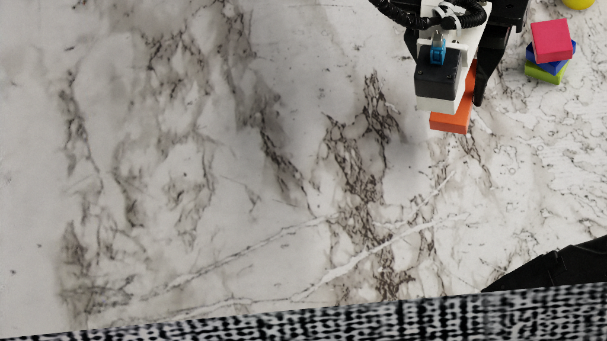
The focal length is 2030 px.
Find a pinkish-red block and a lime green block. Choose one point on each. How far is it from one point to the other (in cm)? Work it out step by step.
Pinkish-red block: pixel (545, 43), depth ≈ 162.1 cm
Lime green block: pixel (531, 67), depth ≈ 164.8 cm
Offset across the image ≈ 1.9 cm
Depth offset = 164.8 − 162.1 = 2.7 cm
Distance = √(offset across the image² + depth offset²) = √(1.9² + 2.7²) = 3.3 cm
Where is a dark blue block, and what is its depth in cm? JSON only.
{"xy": [529, 51], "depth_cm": 163.7}
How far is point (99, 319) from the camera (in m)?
1.587
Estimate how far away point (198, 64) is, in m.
1.689
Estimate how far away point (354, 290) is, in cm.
158.3
